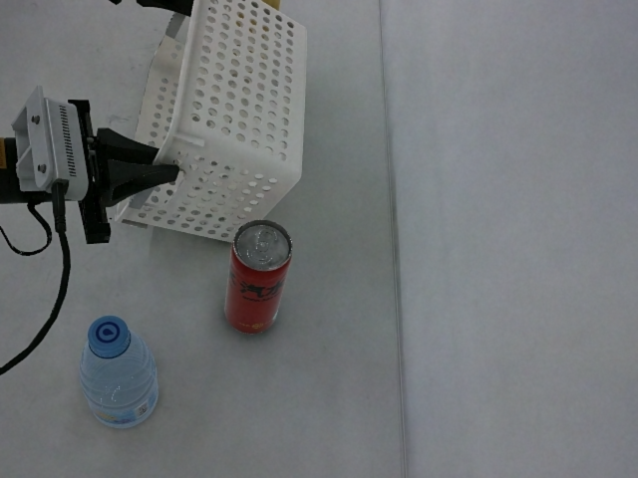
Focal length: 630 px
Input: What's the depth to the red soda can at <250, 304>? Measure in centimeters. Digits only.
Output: 62.4
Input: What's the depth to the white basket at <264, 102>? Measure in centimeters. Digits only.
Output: 65.2
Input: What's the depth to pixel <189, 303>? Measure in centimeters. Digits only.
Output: 70.1
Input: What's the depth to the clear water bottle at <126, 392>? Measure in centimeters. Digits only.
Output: 54.0
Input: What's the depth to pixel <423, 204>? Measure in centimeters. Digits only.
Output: 68.2
